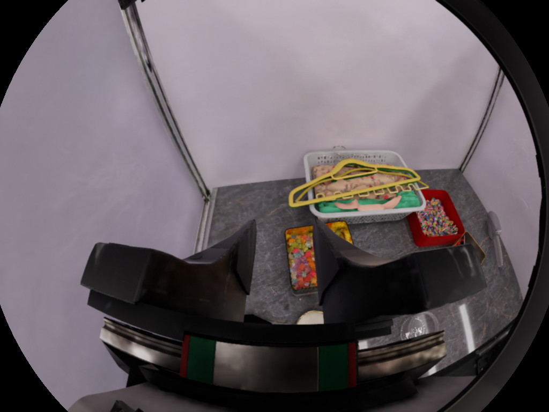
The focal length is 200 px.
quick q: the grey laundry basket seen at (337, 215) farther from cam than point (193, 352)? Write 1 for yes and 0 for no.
1
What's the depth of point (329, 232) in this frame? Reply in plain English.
Maybe 11.1 cm.
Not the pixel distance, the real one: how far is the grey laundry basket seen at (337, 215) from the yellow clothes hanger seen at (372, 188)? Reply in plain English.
My estimate is 13.2 cm.
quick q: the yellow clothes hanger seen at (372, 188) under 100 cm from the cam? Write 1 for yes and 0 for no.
1
